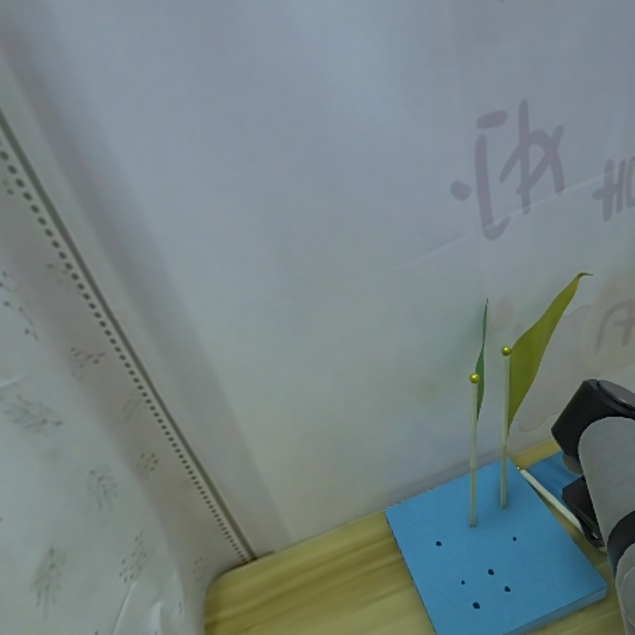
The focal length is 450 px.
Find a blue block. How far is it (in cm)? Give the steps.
Pixel: (514, 551)
Endpoints: (417, 589), (560, 525)
Size in the image = √((560 − 417)² + (589 − 525)²) = 157 px
Actual size ≈ 19.6 cm
Distance = focal length × actual size ÷ size in the image = 450 × 19.6 ÷ 157 = 56.2 cm
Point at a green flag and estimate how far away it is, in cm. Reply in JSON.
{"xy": [474, 386], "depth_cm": 42.3}
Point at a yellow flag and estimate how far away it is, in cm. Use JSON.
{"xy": [522, 360], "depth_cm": 48.0}
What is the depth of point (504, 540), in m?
0.565
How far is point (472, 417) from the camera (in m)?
0.452
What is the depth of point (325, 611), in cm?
57.6
